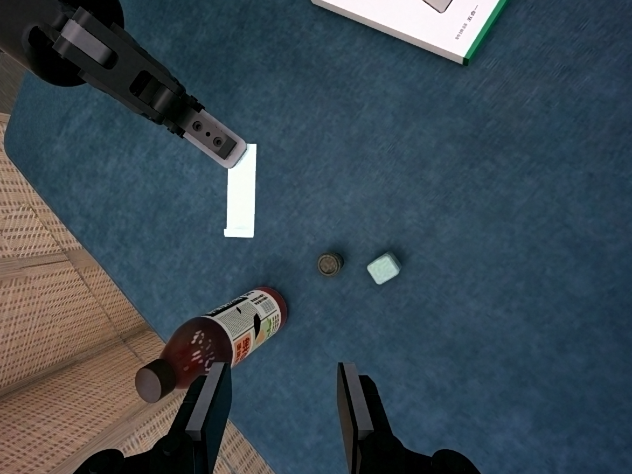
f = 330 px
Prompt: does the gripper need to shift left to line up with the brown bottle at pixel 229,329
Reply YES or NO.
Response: YES

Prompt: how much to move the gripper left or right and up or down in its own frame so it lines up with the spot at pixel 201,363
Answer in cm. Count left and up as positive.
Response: +7.9, -8.9

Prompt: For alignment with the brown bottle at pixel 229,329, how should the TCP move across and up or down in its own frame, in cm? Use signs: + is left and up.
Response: +6.2, -7.9

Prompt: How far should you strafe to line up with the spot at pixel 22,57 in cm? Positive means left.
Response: +15.8

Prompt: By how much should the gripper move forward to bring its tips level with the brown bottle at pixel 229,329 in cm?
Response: 17.6

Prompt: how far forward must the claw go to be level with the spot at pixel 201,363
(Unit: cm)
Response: 13.5

